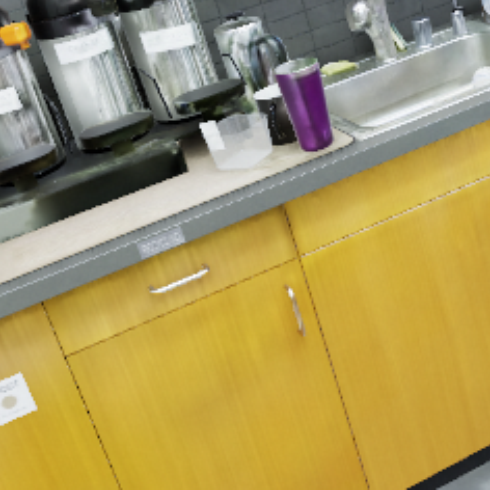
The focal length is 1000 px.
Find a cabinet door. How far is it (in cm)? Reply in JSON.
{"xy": [447, 345], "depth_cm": 203.8}
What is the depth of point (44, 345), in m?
1.68
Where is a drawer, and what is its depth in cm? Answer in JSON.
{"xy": [235, 250], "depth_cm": 178.4}
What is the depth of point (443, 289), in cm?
199.7
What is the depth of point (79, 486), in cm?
177.2
